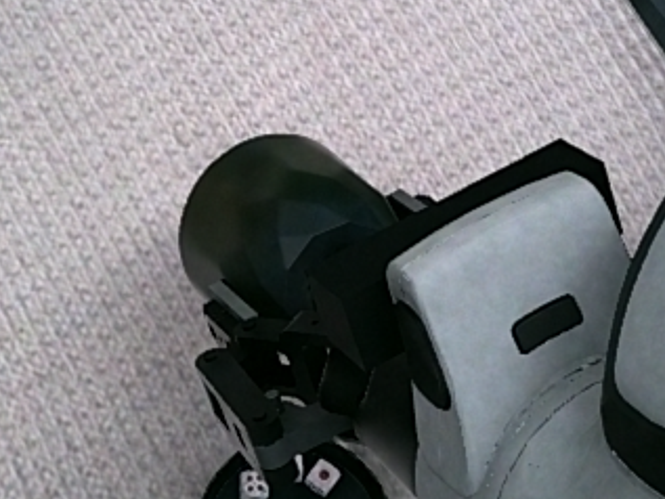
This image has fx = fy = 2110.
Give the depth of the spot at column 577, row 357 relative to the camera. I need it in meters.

0.592

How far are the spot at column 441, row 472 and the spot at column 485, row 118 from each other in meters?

0.380

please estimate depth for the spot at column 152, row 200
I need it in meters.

0.925

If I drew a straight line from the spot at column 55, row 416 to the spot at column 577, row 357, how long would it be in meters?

0.353

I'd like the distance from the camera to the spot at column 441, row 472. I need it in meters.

0.601

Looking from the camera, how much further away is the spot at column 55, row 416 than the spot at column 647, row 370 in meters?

0.365

